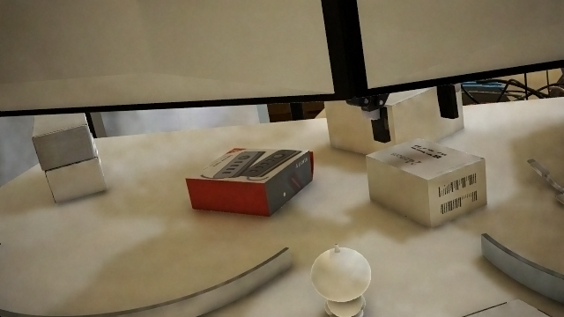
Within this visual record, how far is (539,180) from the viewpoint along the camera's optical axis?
28.39 inches

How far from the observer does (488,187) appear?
72.8 cm

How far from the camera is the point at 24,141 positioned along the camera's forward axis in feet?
4.530

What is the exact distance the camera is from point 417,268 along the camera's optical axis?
0.587 metres

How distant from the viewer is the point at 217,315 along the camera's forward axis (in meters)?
0.566

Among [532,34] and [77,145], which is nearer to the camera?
[532,34]

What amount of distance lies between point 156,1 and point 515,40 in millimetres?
249

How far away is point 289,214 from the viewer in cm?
74.7

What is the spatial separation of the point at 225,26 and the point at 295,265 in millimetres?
273

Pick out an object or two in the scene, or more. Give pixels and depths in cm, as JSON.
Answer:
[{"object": "white box", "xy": [68, 142], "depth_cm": 89.5}, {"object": "small box", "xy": [419, 164], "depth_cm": 68.0}, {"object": "short white cable", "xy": [541, 172], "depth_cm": 70.7}]

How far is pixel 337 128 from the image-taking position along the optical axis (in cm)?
92.4

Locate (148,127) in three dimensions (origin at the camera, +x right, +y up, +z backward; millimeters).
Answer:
(-387, 91, -1829)

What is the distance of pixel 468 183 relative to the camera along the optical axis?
66.4cm

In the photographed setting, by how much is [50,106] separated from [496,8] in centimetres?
38.4

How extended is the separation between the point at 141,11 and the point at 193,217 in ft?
1.224

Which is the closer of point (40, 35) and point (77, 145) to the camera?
point (40, 35)

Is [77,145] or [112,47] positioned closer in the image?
[112,47]

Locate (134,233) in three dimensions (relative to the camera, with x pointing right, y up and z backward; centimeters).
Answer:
(-18.0, -9.2, -76.8)
